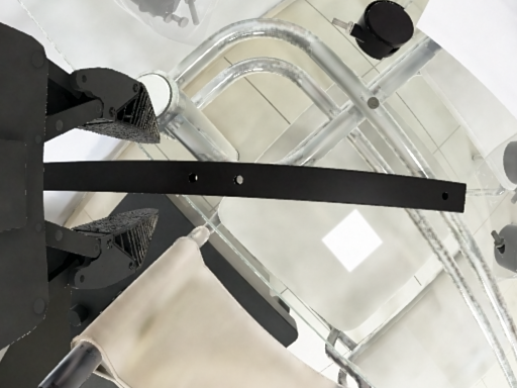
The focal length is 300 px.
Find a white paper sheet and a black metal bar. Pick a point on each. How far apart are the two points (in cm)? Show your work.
White paper sheet: at (488, 17), depth ≈ 20.3 cm
Black metal bar: at (127, 181), depth ≈ 21.2 cm
Gap in the image plane ≈ 38.7 cm
Depth gap = 21.2 − 20.3 = 0.9 cm
Distance = √(gap in the image plane² + depth gap²) = √(38.7² + 0.9²) = 38.7 cm
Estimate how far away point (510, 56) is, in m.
0.21
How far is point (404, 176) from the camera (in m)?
0.21
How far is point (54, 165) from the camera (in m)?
0.21
